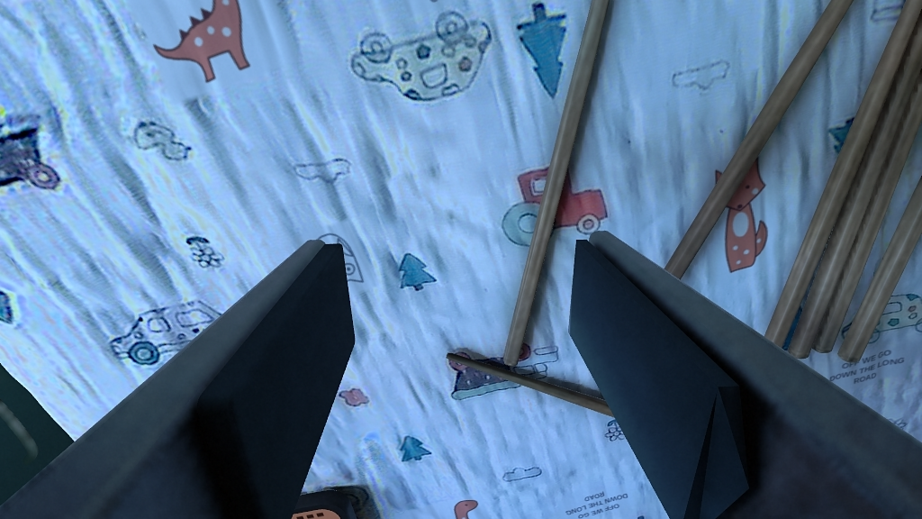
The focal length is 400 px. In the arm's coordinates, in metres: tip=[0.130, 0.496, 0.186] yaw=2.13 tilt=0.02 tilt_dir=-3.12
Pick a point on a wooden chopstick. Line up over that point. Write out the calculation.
Wooden chopstick: at (540, 237)
Going straight down, the gripper lands at: (448, 192)
Error right in the image ≈ 0.039 m
Error up in the image ≈ -0.019 m
Image right, in the arm's axes = (cos(yaw), sin(yaw)) = (cos(2.13), sin(2.13)) = (-0.531, 0.848)
Image up, in the arm's axes = (-sin(yaw), cos(yaw)) = (-0.848, -0.531)
Move = error right × image right + error up × image up = 0.039 × (-0.531, 0.848) + (-0.019) × (-0.848, -0.531) = (-0.005, 0.043) m
New position = tip + move = (0.130, 0.496) + (-0.005, 0.043) = (0.125, 0.539) m
Length of the move = √((-0.005)² + 0.043²) = 0.043 m
Lined up already (within 0.02 m)? 0.043 ≥ 0.02, so no
